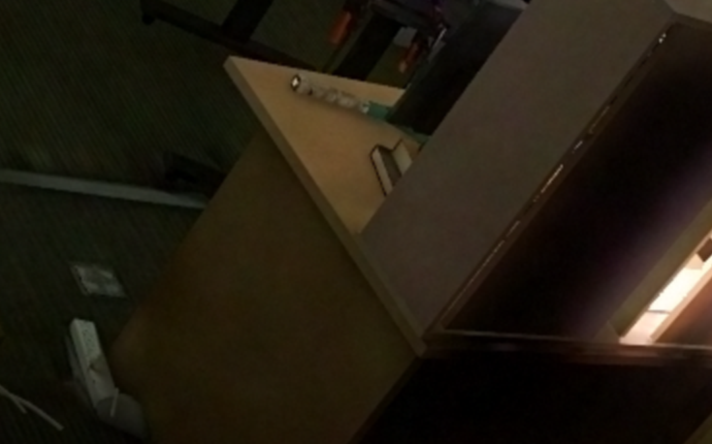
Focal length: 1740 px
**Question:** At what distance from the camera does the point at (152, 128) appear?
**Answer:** around 15.8 feet

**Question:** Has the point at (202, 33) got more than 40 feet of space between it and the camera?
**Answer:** no

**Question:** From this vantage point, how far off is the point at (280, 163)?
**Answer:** around 11.6 feet

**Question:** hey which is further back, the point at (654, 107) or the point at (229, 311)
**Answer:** the point at (229, 311)

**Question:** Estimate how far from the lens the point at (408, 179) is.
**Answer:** around 10.5 feet

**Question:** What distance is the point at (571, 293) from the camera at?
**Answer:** around 10.9 feet

